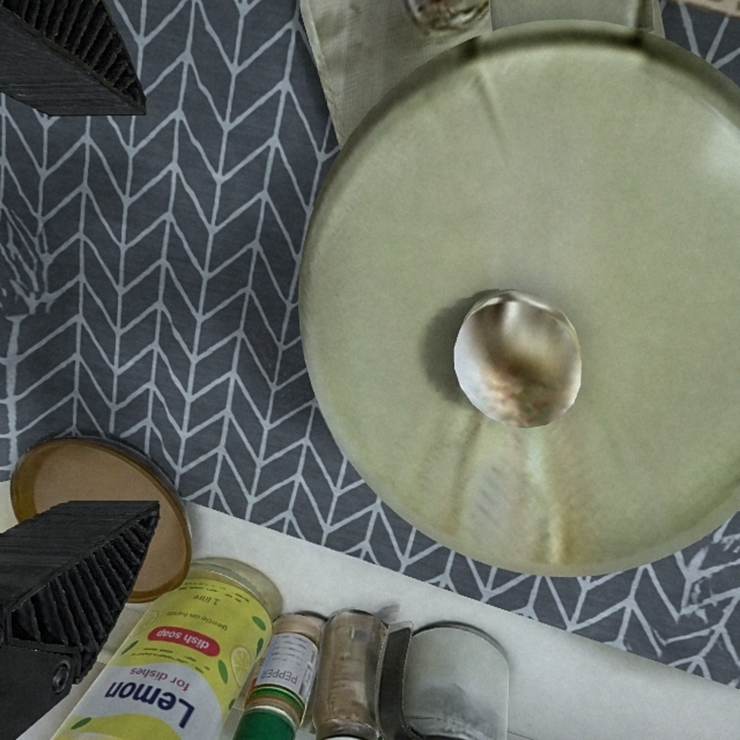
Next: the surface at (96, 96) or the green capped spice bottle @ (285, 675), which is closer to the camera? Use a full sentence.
For the surface at (96, 96) versus the green capped spice bottle @ (285, 675), closer to the camera is the surface at (96, 96).
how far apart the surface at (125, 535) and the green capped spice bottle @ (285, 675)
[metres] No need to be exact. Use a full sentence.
The estimated distance from the green capped spice bottle @ (285, 675) to the surface at (125, 535) is 0.35 metres.
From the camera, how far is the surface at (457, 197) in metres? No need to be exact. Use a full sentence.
Along the camera's viewing axis, the surface at (457, 197) is 0.16 metres out.
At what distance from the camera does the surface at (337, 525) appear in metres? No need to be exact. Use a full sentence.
The surface at (337, 525) is at a depth of 0.47 metres.
